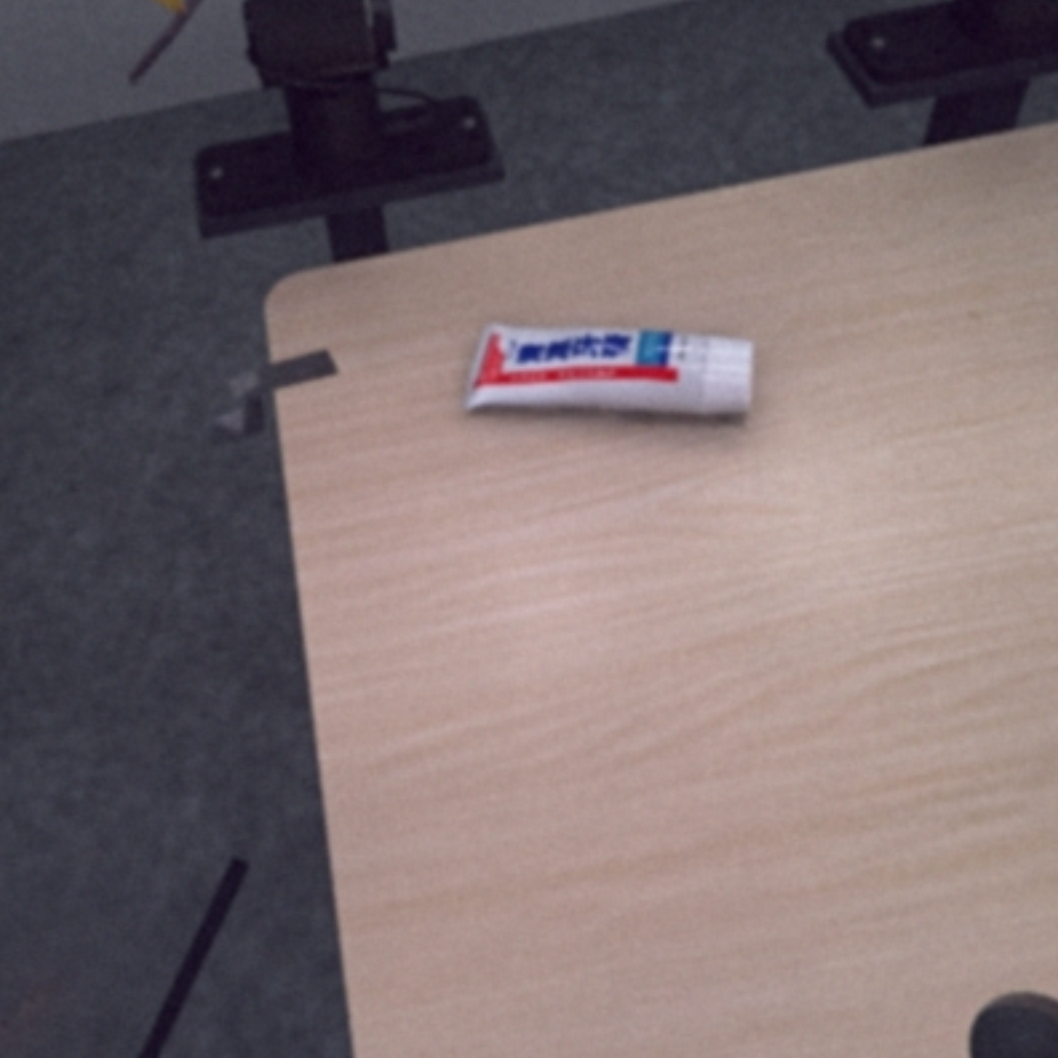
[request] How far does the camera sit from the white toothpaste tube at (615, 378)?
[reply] Approx. 0.608 m.
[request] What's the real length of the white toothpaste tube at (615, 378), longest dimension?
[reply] Approx. 0.152 m.
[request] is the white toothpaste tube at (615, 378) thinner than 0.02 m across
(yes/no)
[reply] No.
